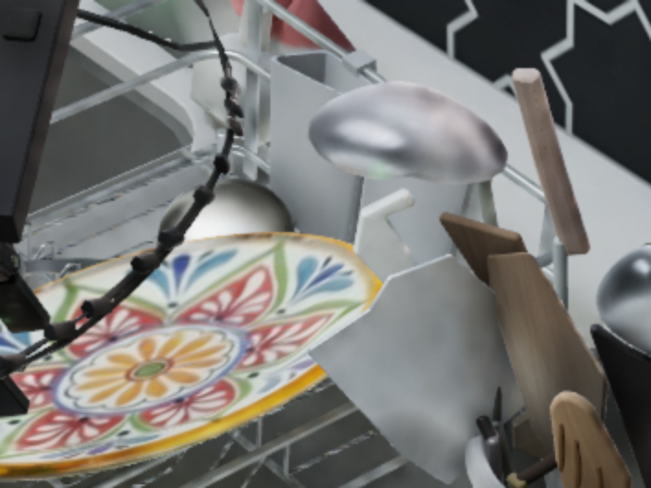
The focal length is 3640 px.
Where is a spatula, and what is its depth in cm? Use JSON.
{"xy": [445, 345], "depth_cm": 167.6}
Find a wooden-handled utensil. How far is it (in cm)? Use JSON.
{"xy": [558, 188], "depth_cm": 169.1}
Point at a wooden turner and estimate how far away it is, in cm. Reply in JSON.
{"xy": [547, 323], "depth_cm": 164.2}
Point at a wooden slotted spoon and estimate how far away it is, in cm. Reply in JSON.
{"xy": [596, 461], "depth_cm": 160.5}
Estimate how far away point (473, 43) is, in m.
2.232
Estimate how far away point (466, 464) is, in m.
1.714
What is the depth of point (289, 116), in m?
2.019
